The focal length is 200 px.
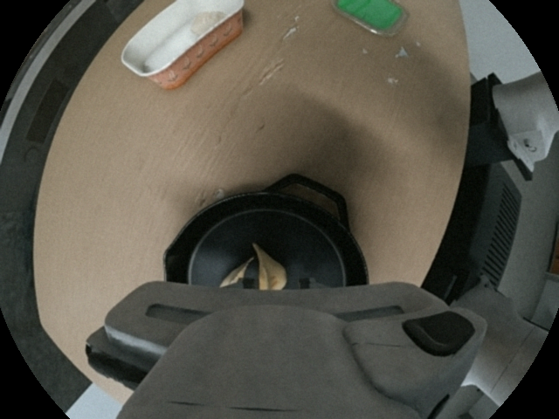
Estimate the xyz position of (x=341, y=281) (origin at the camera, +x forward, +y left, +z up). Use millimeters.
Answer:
(214, -70, -82)

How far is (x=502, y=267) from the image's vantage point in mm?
315

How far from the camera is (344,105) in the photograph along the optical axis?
0.214 metres

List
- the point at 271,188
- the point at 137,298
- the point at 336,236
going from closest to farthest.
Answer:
the point at 137,298 → the point at 271,188 → the point at 336,236

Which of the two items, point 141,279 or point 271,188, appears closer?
point 271,188

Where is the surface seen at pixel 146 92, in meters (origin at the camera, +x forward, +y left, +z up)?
(0.211, 0.188, 0.166)

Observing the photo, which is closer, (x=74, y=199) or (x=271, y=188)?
(x=271, y=188)

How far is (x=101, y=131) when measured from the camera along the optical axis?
0.695ft

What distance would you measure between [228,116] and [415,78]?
0.277 metres

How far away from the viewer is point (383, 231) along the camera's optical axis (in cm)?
21.8

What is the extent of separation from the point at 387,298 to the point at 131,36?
1.703ft

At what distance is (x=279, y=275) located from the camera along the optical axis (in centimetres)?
19.0

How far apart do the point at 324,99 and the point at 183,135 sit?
0.172m

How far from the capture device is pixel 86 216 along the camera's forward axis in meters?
0.215

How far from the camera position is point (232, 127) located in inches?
8.43

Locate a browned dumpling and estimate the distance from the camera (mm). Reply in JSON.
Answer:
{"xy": [270, 268], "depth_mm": 185}

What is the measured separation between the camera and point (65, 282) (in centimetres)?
21.7

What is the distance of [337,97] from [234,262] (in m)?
0.226
